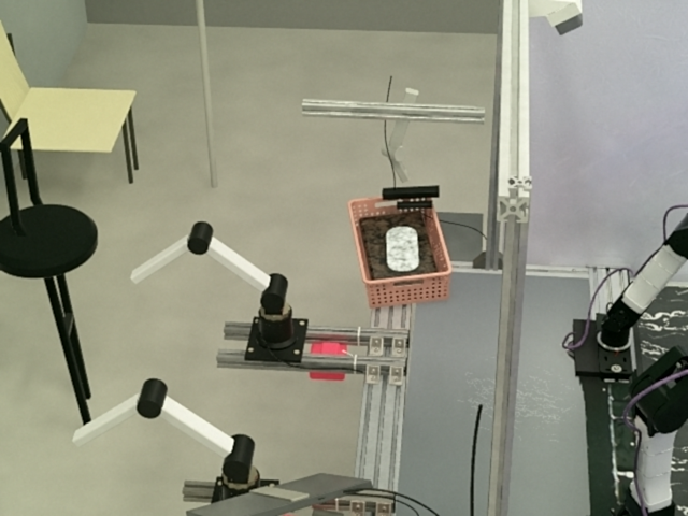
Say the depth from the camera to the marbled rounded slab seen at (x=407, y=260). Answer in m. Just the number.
3.29
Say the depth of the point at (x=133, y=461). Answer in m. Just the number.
3.93
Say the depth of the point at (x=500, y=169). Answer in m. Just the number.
1.86
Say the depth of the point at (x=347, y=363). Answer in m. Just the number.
3.04
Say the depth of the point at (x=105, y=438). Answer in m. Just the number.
4.01
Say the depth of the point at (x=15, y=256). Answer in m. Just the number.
3.62
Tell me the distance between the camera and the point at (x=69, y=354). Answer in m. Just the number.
3.84
